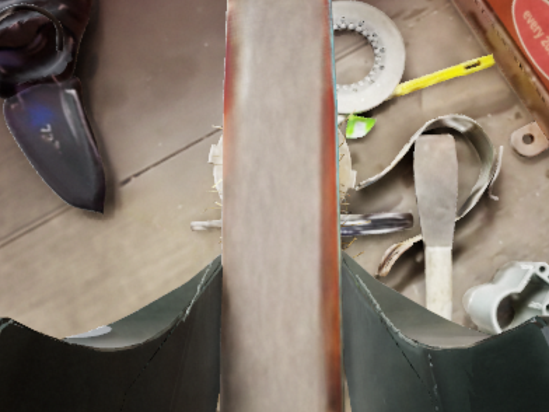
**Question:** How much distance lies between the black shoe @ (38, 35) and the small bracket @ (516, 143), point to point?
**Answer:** Best guess: 42.0cm.

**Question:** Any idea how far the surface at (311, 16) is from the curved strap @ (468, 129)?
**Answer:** The distance is about 25.9cm.

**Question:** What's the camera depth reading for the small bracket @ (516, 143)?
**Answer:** Roughly 34.9cm.

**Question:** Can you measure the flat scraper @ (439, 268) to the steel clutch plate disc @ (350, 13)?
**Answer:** Somewhere around 23.6cm.

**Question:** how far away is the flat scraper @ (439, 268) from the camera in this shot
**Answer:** Depth: 32.4cm.

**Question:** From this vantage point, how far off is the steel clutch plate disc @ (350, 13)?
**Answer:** I'd estimate 36.8cm.

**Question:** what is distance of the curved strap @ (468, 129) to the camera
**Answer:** Depth: 34.4cm.

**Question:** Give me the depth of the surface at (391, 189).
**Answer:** It's 35.4cm away.

